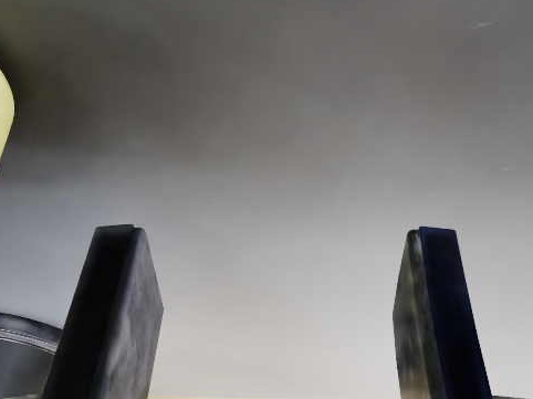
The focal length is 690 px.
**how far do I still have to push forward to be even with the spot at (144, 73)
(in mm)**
Around 129 mm

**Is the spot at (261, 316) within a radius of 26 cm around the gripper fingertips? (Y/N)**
N

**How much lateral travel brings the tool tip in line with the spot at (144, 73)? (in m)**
Left by 0.051 m

